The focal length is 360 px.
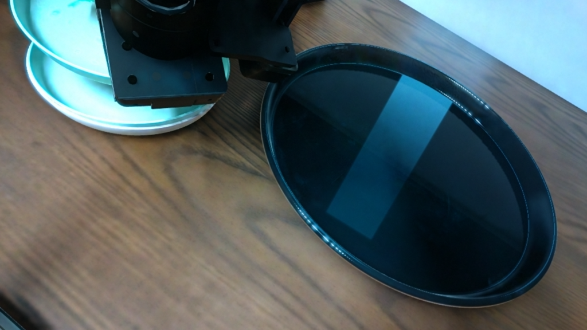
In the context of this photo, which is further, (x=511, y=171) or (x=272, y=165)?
(x=511, y=171)

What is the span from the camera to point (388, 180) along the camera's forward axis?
1.295 ft

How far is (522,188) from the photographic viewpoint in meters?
0.454

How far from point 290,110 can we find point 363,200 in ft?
0.442

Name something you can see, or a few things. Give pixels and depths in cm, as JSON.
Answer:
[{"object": "black round tray", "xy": [356, 171], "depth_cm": 38.8}, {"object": "white plate", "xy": [174, 125], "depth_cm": 33.2}]

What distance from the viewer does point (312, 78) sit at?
464 mm

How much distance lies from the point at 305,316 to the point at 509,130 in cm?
39.0

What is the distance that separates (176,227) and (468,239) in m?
0.295

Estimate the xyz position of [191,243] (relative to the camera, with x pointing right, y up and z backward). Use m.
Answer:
(-0.084, -0.065, -0.292)

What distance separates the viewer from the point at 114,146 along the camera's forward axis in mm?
324

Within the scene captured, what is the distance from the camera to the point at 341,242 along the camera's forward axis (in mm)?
330

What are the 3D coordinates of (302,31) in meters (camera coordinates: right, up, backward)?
(0.014, 0.199, -0.529)

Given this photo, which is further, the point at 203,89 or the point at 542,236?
the point at 542,236

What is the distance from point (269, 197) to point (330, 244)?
0.250 ft

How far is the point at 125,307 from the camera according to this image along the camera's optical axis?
25.1cm

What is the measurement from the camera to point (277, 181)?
12.82 inches

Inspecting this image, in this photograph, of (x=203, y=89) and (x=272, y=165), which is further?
(x=272, y=165)

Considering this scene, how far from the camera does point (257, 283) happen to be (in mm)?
288
